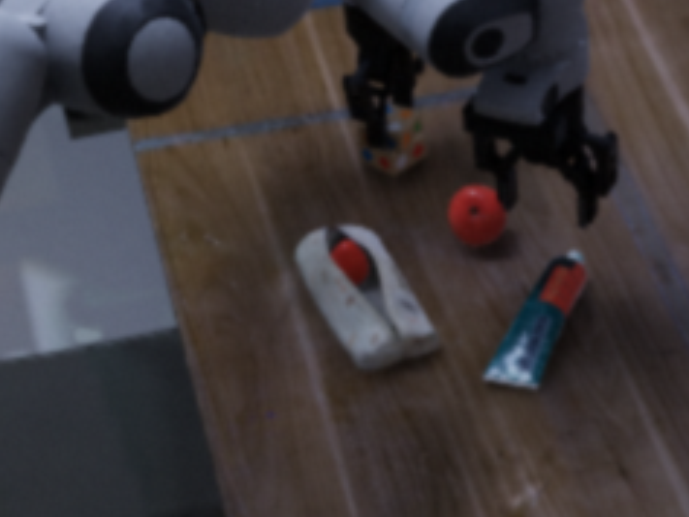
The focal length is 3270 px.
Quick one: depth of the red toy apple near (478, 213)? Its depth is about 3.18m.
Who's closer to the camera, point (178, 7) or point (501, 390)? Point (178, 7) is closer to the camera.
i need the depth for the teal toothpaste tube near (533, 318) Roughly 3.06m.
